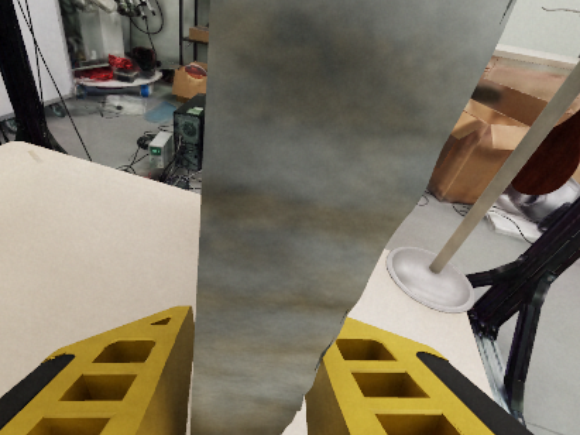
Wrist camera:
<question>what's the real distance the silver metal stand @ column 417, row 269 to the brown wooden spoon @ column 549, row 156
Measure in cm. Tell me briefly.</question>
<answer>Around 24.1 centimeters, point to point.</answer>
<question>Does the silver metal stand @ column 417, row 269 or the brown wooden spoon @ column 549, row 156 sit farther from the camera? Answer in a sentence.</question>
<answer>It would be the silver metal stand.</answer>
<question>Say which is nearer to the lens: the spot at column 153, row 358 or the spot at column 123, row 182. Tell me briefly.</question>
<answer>Going with the spot at column 153, row 358.</answer>
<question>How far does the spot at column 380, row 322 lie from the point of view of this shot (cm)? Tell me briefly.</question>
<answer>Roughly 48.7 centimeters from the viewpoint.</answer>
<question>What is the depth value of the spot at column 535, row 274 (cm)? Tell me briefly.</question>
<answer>Close to 115.3 centimeters.</answer>
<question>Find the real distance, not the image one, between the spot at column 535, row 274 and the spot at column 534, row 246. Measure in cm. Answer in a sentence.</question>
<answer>I get 9.4 centimeters.</answer>
